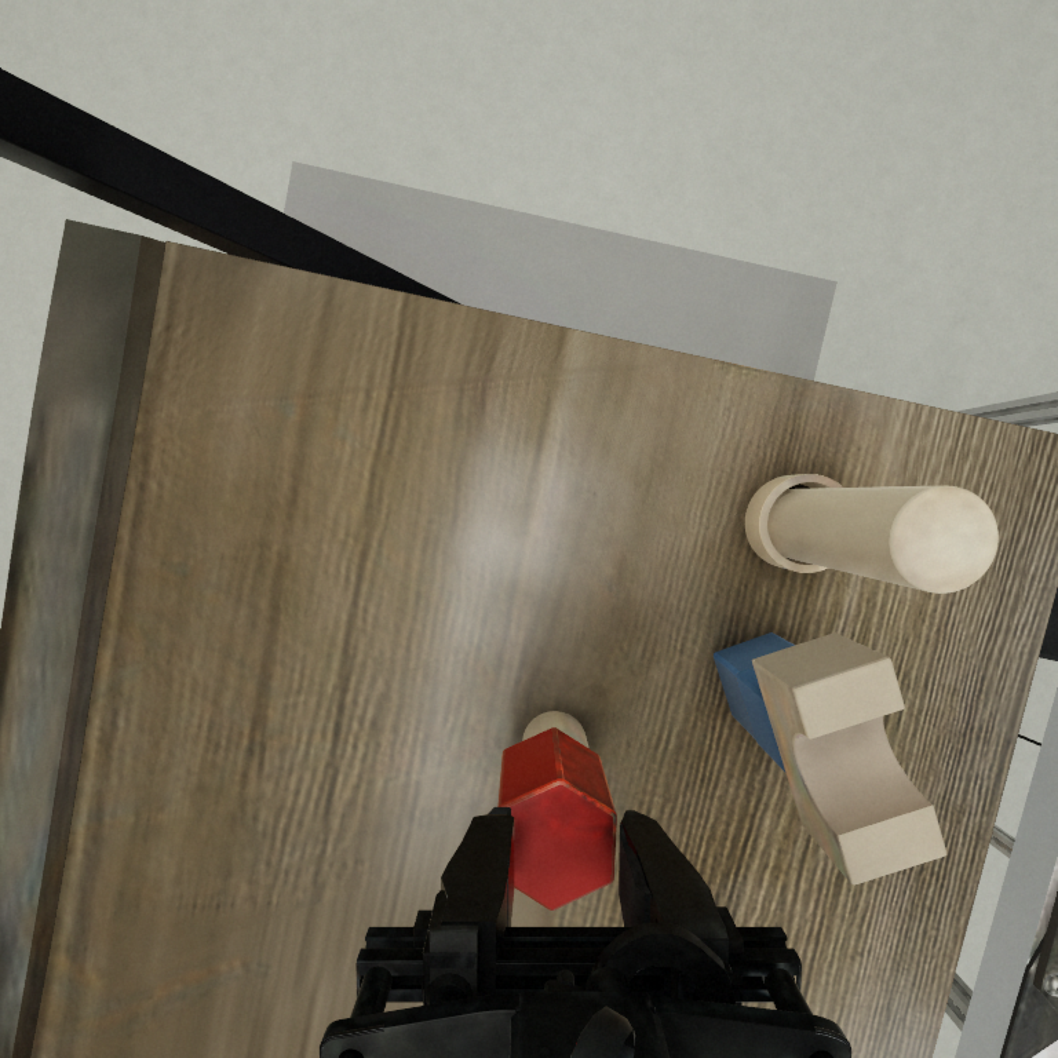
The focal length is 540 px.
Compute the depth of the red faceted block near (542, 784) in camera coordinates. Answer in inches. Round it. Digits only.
7
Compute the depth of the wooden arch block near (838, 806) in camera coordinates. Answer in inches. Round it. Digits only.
6
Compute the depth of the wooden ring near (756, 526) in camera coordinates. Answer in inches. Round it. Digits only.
9
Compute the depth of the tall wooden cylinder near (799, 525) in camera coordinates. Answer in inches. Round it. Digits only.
8
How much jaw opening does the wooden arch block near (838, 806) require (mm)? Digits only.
33
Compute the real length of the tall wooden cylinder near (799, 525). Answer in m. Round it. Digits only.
0.07
